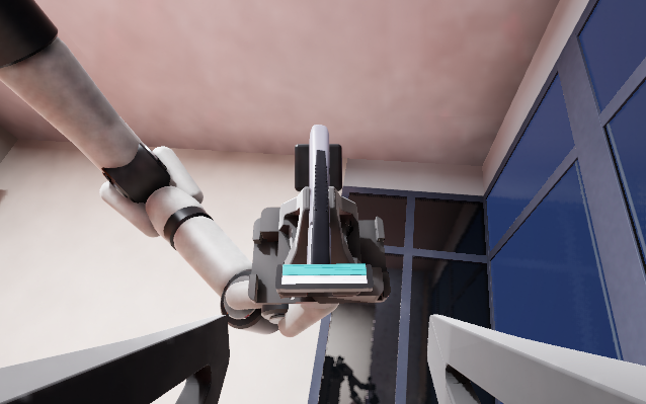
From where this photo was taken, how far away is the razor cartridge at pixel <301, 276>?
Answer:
14.2 cm
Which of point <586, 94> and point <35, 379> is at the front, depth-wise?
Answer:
Point <35, 379>
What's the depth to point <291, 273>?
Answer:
14.2 cm
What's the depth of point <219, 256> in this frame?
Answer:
40.6 cm
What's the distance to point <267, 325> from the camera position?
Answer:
36.8 cm
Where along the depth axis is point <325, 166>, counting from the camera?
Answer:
19.4 cm
